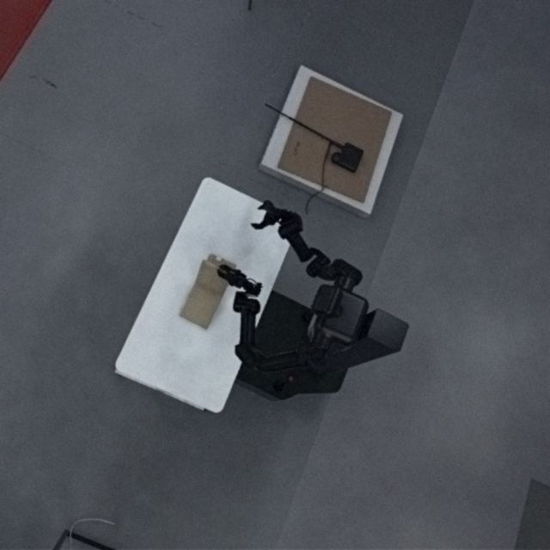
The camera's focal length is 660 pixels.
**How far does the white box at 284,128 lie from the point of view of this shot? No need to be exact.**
16ft.

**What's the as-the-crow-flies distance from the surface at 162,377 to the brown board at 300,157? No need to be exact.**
7ft.

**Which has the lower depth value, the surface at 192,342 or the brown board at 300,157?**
The surface at 192,342.

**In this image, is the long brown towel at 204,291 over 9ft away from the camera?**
Yes.

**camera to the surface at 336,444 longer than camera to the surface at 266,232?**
Yes.

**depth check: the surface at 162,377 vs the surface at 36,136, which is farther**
The surface at 36,136.

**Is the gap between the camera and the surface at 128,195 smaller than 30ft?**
Yes.

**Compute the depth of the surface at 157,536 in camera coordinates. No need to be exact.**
13ft.

